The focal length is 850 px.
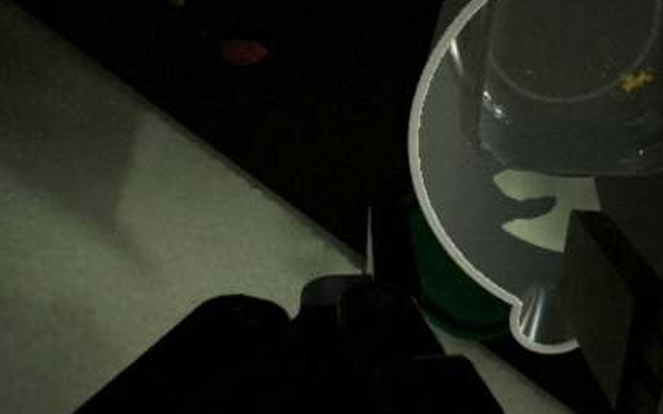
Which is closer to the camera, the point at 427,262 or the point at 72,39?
the point at 72,39

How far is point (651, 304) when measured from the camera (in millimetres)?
132

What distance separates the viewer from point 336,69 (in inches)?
14.07

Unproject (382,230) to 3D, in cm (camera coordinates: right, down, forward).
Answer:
(0.9, 0.4, 15.3)

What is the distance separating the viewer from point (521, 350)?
424mm

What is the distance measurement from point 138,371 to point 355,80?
267 millimetres

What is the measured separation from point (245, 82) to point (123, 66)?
52 millimetres

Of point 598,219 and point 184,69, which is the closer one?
point 598,219

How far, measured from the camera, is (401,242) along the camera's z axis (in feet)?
0.488

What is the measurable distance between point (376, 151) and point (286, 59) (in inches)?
2.22

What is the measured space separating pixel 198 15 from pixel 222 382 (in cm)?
26.6

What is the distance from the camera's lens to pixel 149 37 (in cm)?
35.4

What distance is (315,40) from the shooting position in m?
0.352

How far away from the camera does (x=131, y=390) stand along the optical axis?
3.97 inches

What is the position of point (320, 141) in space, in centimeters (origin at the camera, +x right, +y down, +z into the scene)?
(-0.5, -2.9, 37.3)

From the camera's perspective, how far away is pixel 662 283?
0.450ft

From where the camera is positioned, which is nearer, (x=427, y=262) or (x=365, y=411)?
(x=365, y=411)
